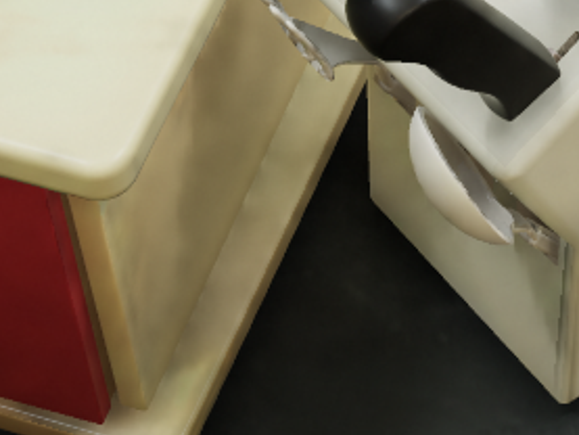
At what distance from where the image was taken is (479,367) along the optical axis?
18.19 inches

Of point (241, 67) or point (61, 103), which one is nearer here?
point (61, 103)

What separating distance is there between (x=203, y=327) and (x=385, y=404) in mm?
44

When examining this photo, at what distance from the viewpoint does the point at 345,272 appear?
1.572ft

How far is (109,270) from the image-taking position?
403mm

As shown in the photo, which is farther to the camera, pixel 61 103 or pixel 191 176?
pixel 191 176

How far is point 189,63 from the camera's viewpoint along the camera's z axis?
0.380 m

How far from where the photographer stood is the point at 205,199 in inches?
17.72

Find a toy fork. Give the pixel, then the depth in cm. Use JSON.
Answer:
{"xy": [327, 55], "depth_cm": 41.4}

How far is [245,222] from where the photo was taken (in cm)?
47.7

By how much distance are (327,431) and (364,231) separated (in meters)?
0.056

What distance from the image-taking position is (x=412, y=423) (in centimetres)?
45.4

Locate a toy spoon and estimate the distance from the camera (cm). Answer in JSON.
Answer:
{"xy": [452, 185], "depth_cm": 36.8}

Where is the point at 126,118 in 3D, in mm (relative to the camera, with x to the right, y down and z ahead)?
(-29, -18, 365)

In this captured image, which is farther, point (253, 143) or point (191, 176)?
point (253, 143)

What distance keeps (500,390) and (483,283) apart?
26 mm

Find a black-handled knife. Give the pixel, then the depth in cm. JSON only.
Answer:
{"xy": [427, 5], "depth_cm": 31.8}

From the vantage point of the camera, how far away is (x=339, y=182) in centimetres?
49.5

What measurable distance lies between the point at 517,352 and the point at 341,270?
4.9 cm

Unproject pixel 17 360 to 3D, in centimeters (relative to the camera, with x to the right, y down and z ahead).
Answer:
(-5.8, 3.0, 43.4)
